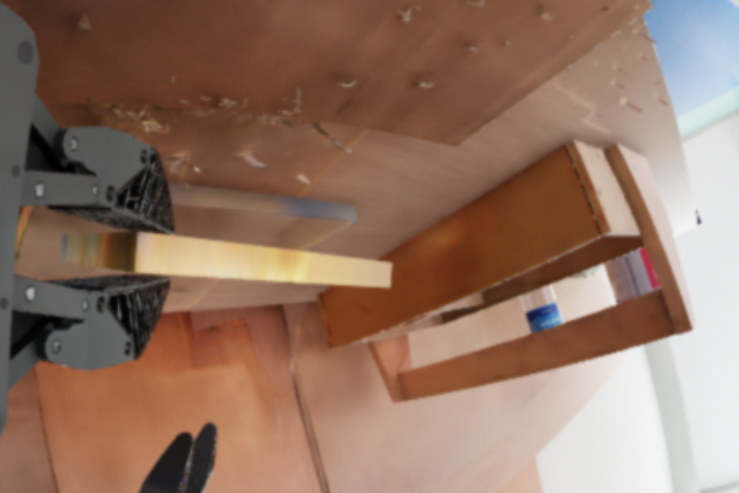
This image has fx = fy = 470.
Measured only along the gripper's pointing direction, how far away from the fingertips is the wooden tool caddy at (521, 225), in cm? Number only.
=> 25.3
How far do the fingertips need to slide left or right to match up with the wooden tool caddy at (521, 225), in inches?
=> right by 9.8
